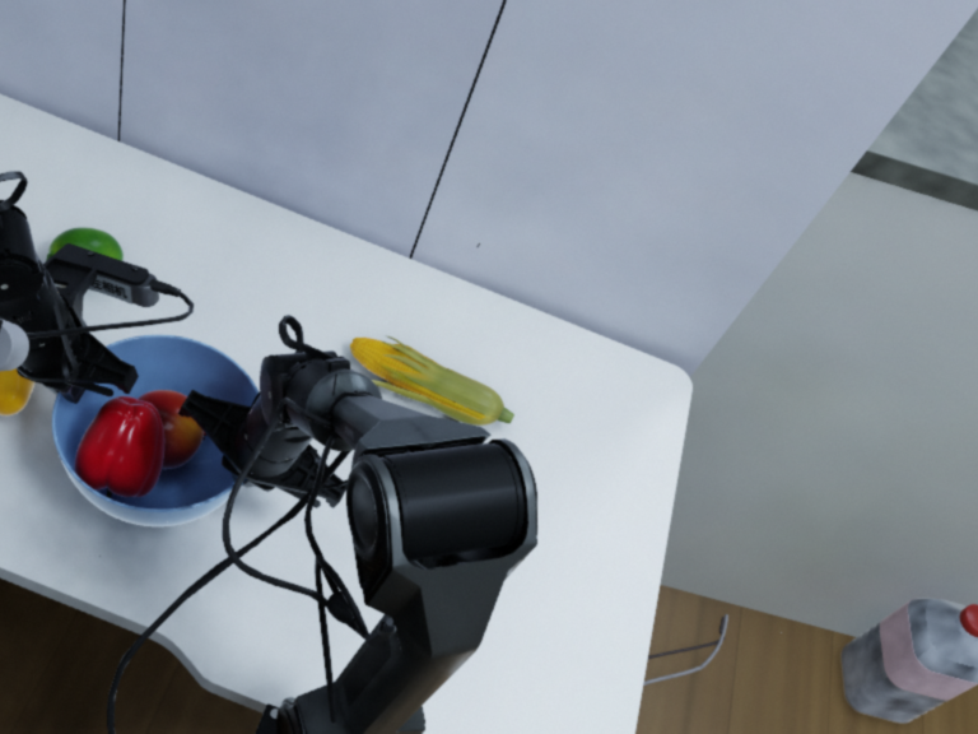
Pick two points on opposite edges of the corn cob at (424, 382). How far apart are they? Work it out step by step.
Physical size ≈ 19.3 cm
Endpoints: (350, 344), (501, 421)
Size in the image = sqrt((501 - 350)^2 + (421 - 344)^2) = 169 px
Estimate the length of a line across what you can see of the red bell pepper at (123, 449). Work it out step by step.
Physical size ≈ 8.6 cm
Endpoints: (105, 487), (148, 402)
Size in the image = sqrt((148 - 105)^2 + (487 - 402)^2) = 95 px
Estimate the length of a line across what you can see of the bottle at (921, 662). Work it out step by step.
Physical size ≈ 17.1 cm
Endpoints: (893, 611), (943, 701)
Size in the image = sqrt((943 - 893)^2 + (701 - 611)^2) = 103 px
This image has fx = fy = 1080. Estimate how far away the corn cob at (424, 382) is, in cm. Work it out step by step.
Distance from the camera = focal length * physical size / size in the image = 1080 * 19.3 / 169 = 123.3 cm
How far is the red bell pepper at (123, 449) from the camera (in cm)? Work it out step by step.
Distance from the camera = focal length * physical size / size in the image = 1080 * 8.6 / 95 = 97.8 cm
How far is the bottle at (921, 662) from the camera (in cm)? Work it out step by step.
Distance from the camera = focal length * physical size / size in the image = 1080 * 17.1 / 103 = 179.3 cm
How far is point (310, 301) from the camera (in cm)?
129.5
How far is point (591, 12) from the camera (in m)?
1.058
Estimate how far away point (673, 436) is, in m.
1.303
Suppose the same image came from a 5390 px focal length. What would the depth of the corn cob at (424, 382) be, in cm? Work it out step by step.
Distance from the camera = focal length * physical size / size in the image = 5390 * 19.3 / 169 = 615.5 cm
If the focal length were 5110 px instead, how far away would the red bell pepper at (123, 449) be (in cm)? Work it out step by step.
Distance from the camera = focal length * physical size / size in the image = 5110 * 8.6 / 95 = 462.6 cm
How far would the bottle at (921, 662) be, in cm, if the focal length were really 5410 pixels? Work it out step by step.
Distance from the camera = focal length * physical size / size in the image = 5410 * 17.1 / 103 = 898.2 cm
